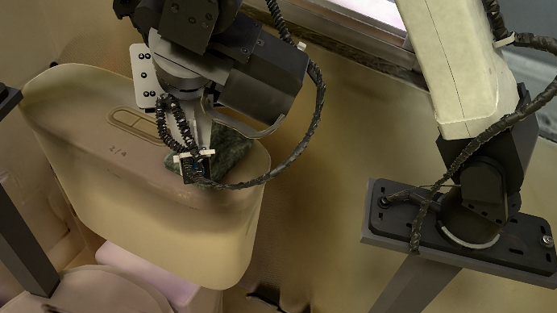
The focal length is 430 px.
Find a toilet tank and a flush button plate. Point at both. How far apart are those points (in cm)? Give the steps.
Toilet tank: at (209, 222), depth ≈ 65.9 cm
Flush button plate: at (145, 137), depth ≈ 64.2 cm
Gap in the image plane ≈ 15.8 cm
Depth gap = 65.9 - 64.2 = 1.7 cm
Total distance = √(gap in the image plane² + depth gap²) = √(15.8² + 1.7²) = 15.9 cm
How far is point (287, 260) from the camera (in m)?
1.173
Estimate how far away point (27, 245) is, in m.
0.713
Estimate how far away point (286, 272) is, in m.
1.220
